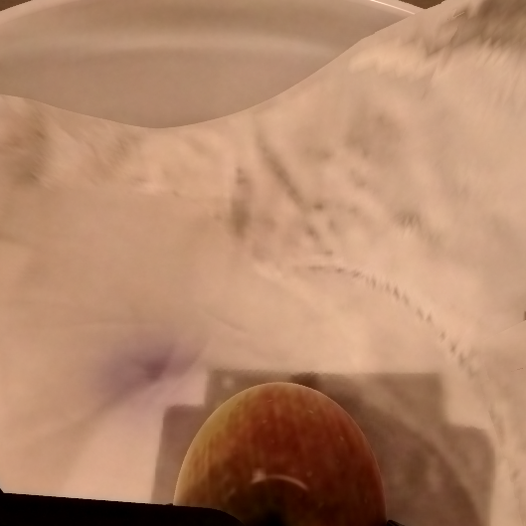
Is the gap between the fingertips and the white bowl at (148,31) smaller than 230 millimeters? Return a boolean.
true
